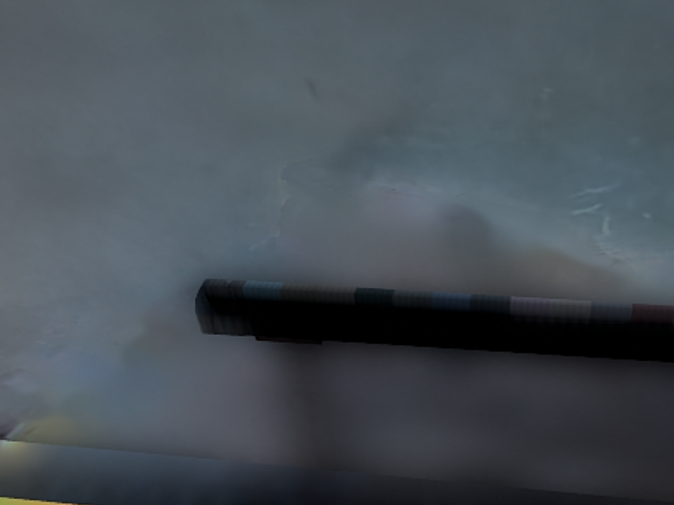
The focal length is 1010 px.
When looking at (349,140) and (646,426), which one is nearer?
(349,140)

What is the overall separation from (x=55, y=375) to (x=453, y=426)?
0.690 meters

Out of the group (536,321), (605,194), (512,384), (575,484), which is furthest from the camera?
(575,484)

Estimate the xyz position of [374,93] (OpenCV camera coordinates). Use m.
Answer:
(0.045, -0.191, 1.215)

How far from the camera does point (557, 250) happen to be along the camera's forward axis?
52.91 inches

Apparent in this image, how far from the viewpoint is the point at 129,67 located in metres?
1.254

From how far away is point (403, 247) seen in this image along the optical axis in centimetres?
139.1

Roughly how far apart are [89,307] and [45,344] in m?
0.148

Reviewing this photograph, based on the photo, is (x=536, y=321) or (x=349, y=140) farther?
(x=536, y=321)

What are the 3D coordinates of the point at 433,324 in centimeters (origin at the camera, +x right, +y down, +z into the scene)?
(13.9, 10.4, 146.7)

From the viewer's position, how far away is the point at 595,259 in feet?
4.407

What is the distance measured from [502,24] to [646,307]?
484 mm

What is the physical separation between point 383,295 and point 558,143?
358mm

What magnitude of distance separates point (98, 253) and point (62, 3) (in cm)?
43.1

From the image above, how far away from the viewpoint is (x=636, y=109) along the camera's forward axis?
116.4 centimetres

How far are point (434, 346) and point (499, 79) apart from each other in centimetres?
47.7

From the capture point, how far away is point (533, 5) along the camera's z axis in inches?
43.02

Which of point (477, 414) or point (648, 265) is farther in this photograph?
point (477, 414)

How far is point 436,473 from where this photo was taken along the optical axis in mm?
1774

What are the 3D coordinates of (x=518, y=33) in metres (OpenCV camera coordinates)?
(0.202, -0.244, 1.121)

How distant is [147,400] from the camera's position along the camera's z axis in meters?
1.769

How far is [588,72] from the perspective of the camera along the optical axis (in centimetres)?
114.0

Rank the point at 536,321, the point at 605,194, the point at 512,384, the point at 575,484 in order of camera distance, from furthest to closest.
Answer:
the point at 575,484 → the point at 512,384 → the point at 536,321 → the point at 605,194
